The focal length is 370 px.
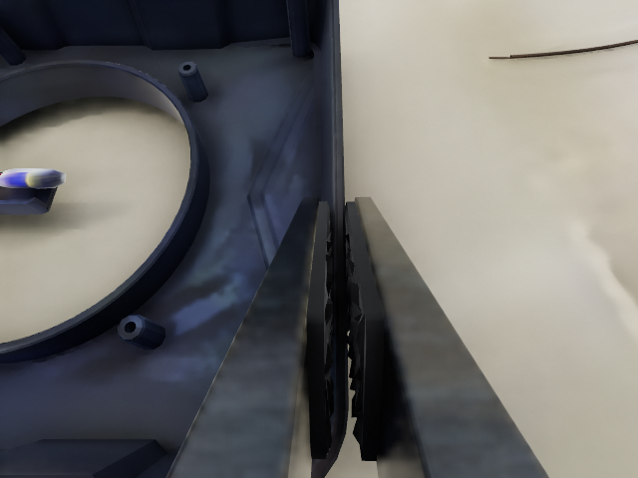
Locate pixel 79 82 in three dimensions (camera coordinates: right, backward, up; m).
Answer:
(-0.093, -0.144, 0.061)

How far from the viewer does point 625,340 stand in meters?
0.115

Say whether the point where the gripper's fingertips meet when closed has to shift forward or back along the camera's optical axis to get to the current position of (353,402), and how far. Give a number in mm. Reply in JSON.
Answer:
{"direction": "back", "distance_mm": 40}

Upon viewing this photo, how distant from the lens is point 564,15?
7.00 inches

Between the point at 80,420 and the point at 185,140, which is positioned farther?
the point at 185,140

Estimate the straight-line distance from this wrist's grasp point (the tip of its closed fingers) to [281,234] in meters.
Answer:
0.027

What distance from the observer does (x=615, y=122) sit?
0.150 meters

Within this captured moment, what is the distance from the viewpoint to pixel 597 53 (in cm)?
16.7

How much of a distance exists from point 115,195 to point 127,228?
0.053ft

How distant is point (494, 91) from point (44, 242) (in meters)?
0.189

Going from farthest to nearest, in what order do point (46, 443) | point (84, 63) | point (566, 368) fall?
point (84, 63) > point (566, 368) > point (46, 443)

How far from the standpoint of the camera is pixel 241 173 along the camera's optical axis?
127 mm

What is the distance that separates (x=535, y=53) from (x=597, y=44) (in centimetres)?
3.2

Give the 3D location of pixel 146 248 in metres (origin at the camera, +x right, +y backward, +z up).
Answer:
(-0.062, -0.131, -0.003)

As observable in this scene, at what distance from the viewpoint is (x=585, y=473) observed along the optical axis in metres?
0.101

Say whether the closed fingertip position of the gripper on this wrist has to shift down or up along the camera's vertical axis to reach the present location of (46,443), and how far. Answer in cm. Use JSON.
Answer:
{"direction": "down", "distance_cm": 4.8}

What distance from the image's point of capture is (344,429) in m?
0.065

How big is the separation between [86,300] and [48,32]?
0.366ft

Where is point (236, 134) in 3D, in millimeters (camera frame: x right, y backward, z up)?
(-30, -133, 38)

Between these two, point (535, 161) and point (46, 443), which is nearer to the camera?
point (46, 443)

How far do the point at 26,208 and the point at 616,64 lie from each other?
9.49 inches

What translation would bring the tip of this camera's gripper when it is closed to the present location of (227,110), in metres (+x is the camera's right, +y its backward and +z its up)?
(-0.039, -0.046, 0.050)

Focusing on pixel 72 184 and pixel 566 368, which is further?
pixel 72 184

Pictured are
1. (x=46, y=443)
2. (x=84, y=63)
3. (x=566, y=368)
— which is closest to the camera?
(x=46, y=443)

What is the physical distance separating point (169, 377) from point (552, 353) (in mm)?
113

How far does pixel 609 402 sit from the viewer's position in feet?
0.354

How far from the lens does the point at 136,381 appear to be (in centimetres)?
9.9
